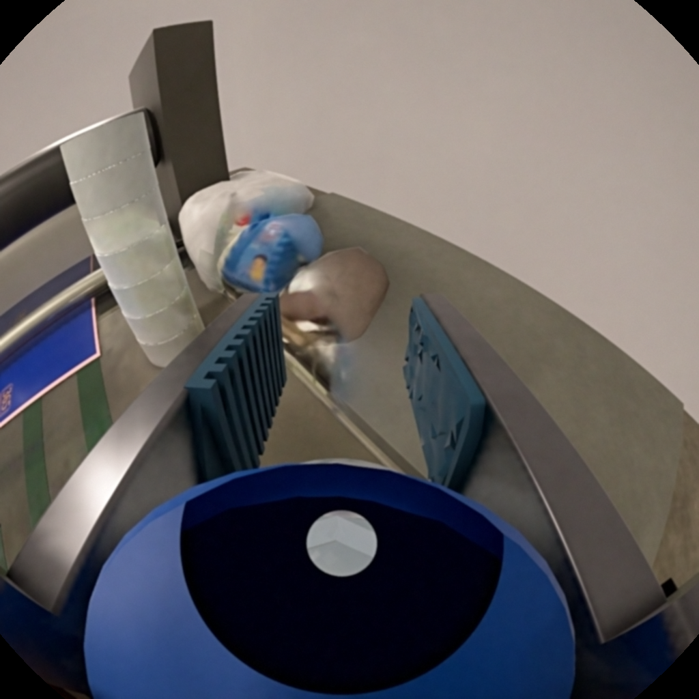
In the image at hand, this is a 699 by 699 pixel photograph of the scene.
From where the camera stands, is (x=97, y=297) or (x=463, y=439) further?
(x=97, y=297)

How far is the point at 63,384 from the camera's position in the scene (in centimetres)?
37.1

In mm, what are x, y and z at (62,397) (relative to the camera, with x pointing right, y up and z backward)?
(-475, -80, -354)

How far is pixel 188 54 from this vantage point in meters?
0.337

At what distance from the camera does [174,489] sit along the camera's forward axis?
29 millimetres

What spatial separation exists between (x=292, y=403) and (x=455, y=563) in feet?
1.213

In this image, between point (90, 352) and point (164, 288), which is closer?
point (164, 288)

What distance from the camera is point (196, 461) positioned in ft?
0.117

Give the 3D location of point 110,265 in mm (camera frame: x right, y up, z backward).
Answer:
(-280, 98, -279)

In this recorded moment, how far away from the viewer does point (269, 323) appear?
0.063 m

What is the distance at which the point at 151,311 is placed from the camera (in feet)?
1.111

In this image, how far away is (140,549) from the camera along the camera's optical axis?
0.012 m

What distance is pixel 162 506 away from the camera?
0.014 m

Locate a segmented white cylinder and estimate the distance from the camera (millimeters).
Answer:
[119,268], 284 millimeters

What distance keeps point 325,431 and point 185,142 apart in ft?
1.965

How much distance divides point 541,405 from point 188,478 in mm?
44

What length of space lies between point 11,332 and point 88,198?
19.03 inches

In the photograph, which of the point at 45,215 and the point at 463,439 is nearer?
the point at 463,439
